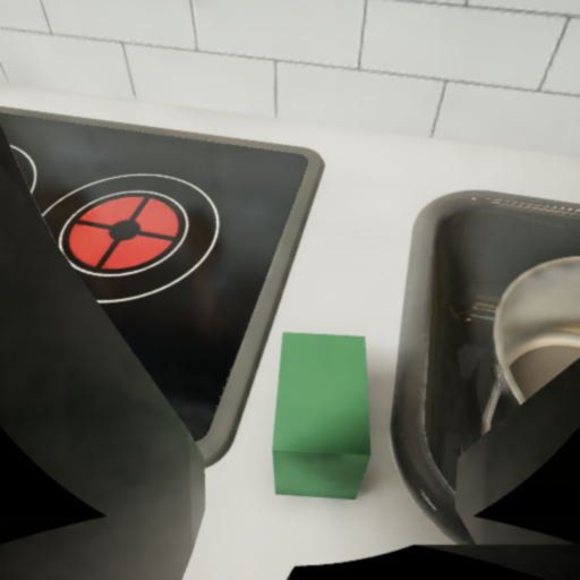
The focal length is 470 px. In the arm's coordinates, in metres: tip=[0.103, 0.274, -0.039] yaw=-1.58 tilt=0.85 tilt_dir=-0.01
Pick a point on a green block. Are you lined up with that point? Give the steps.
Green block: at (315, 429)
Spot straight below the gripper: (318, 545)
Gap right in the image ≈ -0.002 m
Gap up in the image ≈ 0.020 m
Image right, in the arm's axes = (cos(yaw), sin(yaw)) = (cos(-1.58), sin(-1.58)) = (-0.009, -1.000)
Image up, in the arm's axes = (-sin(yaw), cos(yaw)) = (1.000, -0.009)
Move = gap right * image right + gap up * image up = -0.002 * (-0.009, -1.000) + 0.020 * (1.000, -0.009) = (0.020, 0.002) m
Goal = tip + move = (0.103, 0.274) + (0.020, 0.002) = (0.123, 0.276) m
Distance to move = sqrt(0.020^2 + 0.002^2) = 0.02010 m
Lined up (within 0.02 m)? 0.02010 >= 0.02, so no
